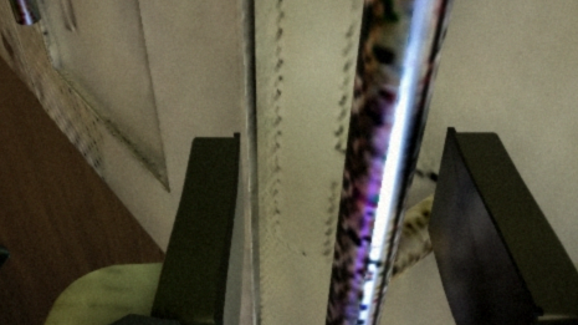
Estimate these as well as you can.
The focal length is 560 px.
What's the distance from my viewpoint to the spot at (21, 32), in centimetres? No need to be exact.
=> 40
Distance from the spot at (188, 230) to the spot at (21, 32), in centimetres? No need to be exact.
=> 39
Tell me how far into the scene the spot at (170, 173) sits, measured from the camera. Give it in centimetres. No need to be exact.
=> 27
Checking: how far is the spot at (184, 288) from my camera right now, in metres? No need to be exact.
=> 0.06
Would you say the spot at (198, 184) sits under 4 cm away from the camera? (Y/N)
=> N.
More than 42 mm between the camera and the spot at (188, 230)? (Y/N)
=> Y.
